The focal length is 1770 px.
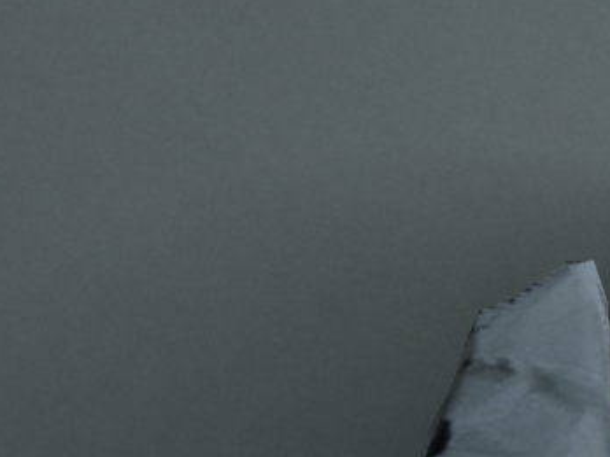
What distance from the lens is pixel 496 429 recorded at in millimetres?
105

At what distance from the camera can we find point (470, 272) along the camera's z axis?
0.22 meters

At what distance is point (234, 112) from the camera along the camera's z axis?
0.712 feet

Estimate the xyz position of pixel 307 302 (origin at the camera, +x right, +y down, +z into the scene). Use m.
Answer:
(0.000, 0.009, 0.207)

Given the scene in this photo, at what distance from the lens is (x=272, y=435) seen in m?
0.20

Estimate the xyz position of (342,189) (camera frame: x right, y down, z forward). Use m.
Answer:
(0.005, -0.005, 0.219)

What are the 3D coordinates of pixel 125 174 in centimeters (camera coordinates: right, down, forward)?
(-2.0, -0.6, 20.4)

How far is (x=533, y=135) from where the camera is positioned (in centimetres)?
24.1

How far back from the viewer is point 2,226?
19.3 cm

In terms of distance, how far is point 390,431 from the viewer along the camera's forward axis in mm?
203

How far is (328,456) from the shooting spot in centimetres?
19.7

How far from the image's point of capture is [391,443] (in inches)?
7.95
